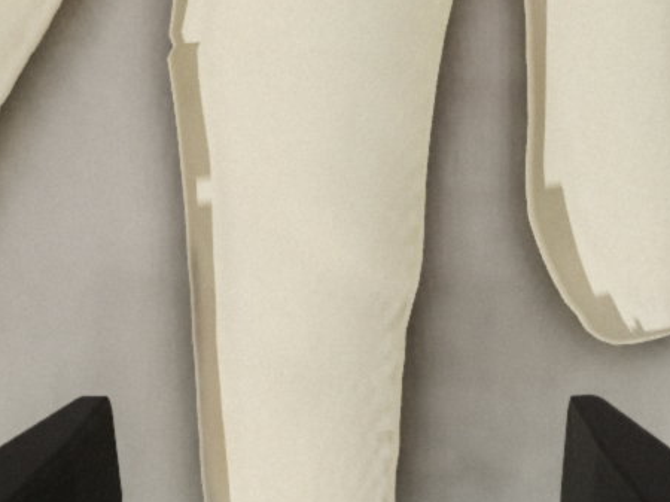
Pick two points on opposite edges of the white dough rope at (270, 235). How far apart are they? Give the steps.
Physical span ~ 3.1 cm
Endpoints: (186, 227), (422, 252)
Span in the image = sqrt((422 - 186)**2 + (252 - 227)**2) = 237 px
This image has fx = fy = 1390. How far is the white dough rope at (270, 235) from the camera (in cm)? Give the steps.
Distance from the camera = focal length * physical span / span in the image = 1390 * 3.1 / 237 = 18.2 cm
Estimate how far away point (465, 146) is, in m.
0.19
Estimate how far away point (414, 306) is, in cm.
19.3
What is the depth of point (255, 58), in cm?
17.1
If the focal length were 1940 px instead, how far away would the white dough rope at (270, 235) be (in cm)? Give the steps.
Distance from the camera = focal length * physical span / span in the image = 1940 * 3.1 / 237 = 25.4 cm
